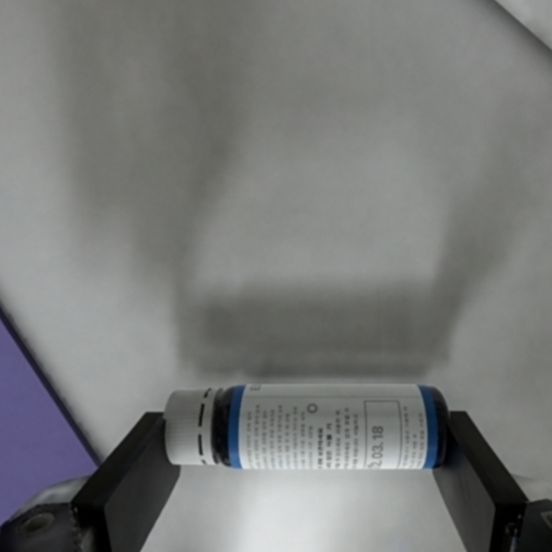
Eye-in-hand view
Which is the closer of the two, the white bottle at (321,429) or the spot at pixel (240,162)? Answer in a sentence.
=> Of the white bottle at (321,429) and the spot at pixel (240,162), the lower depth value goes to the white bottle at (321,429).
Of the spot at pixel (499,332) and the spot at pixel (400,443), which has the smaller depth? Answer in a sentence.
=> The spot at pixel (499,332) and the spot at pixel (400,443) differ in depth, and the closer of them is the spot at pixel (400,443).
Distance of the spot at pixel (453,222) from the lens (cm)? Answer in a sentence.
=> The spot at pixel (453,222) lies at roughly 11.4 centimetres from the camera.
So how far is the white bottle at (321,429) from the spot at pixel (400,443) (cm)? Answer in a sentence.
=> Between the white bottle at (321,429) and the spot at pixel (400,443), the distance is 2.1 centimetres.
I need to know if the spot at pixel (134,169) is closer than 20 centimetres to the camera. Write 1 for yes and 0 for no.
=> 1
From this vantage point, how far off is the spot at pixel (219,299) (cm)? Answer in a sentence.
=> Relative to the camera, the spot at pixel (219,299) sits at a depth of 12.7 centimetres.
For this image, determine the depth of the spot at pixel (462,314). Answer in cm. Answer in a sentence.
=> From the viewpoint of this photo, the spot at pixel (462,314) is 11.8 centimetres away.
